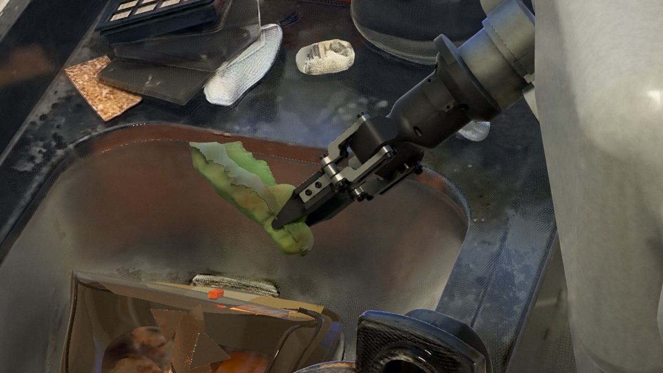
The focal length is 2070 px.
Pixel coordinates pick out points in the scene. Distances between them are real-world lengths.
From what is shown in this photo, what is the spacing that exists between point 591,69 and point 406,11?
779 millimetres

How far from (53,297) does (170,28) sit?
0.268m

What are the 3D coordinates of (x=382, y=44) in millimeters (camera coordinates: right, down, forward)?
(47, -132, 1912)

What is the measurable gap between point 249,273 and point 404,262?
0.543 ft

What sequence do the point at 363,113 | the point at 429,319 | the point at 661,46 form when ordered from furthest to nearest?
the point at 363,113, the point at 429,319, the point at 661,46

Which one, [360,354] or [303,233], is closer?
[360,354]

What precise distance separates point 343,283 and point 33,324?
289 millimetres

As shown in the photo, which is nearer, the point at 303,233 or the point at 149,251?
the point at 303,233

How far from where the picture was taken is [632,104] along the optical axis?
108.2cm

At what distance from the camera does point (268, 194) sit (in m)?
1.656

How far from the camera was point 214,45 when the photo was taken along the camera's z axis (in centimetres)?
188.9

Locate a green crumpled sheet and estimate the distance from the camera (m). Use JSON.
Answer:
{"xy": [234, 185], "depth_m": 1.659}

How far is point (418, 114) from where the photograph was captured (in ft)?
5.310

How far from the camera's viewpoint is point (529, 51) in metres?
1.592

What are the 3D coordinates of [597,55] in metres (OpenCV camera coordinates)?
(0.144, -0.071, 1.118)

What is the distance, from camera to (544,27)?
128.3cm

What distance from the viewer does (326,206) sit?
1.676 m

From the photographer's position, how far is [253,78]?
1.897 m
